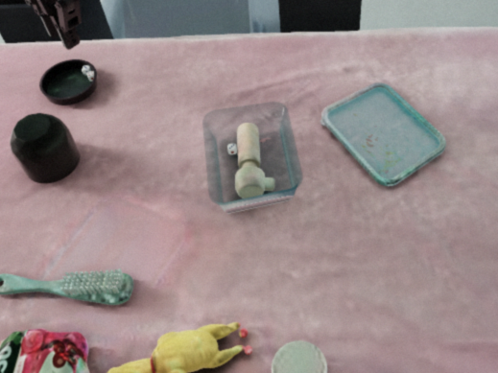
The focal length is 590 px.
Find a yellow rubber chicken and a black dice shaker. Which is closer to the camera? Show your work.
Yellow rubber chicken: pixel (178, 359), depth ≈ 58.2 cm
Black dice shaker: pixel (48, 147), depth ≈ 72.8 cm
Depths: 58.2 < 72.8
Answer: yellow rubber chicken
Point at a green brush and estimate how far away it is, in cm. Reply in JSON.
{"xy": [102, 286], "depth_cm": 64.5}
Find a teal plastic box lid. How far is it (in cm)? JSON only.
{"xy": [396, 143], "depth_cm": 77.3}
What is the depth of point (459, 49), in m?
0.889
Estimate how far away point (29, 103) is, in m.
0.860
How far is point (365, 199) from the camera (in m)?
0.730
